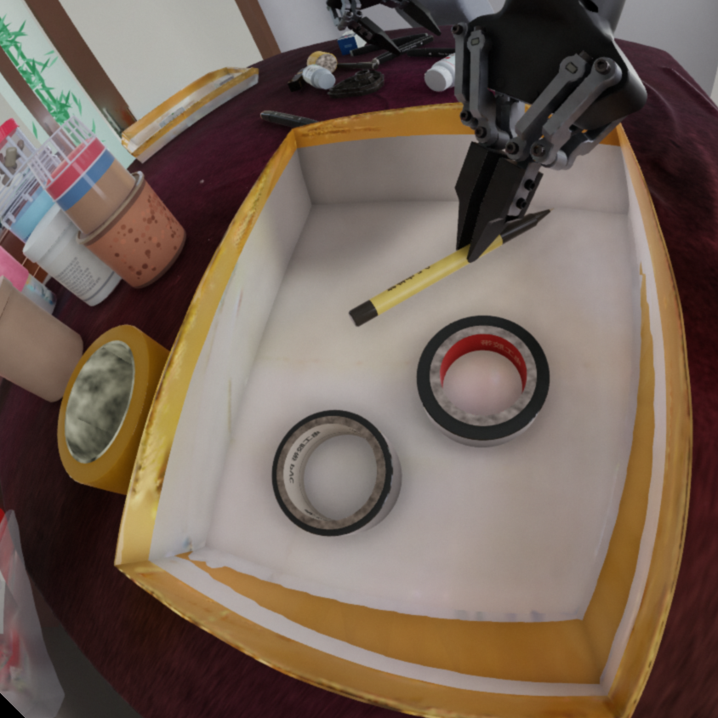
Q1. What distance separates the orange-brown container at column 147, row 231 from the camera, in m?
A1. 0.263 m.

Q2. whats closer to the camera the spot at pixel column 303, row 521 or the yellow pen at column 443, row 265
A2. The spot at pixel column 303, row 521.

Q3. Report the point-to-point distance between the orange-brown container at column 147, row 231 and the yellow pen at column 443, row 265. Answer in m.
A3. 0.257 m.

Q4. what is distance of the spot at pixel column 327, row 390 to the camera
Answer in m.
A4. 0.191 m.

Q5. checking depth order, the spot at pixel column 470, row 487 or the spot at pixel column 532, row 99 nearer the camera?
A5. The spot at pixel column 532, row 99.

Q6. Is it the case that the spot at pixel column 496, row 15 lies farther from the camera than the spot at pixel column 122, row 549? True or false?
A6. False.

